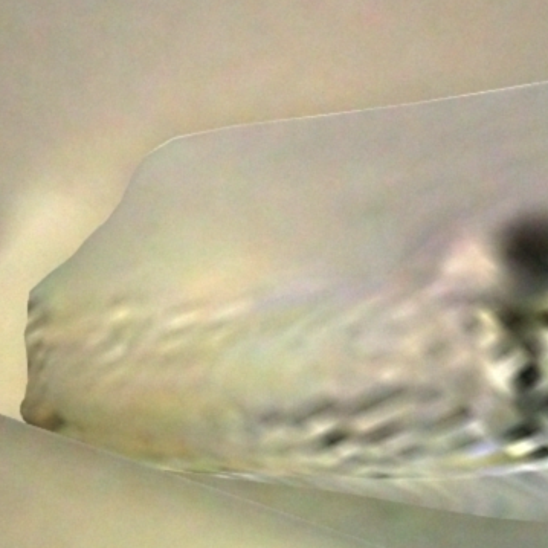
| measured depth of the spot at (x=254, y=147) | 15.1 inches. |
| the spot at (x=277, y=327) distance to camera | 13.1 inches. |
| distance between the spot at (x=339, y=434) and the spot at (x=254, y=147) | 3.9 inches. |
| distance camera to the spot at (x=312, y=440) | 12.8 inches. |
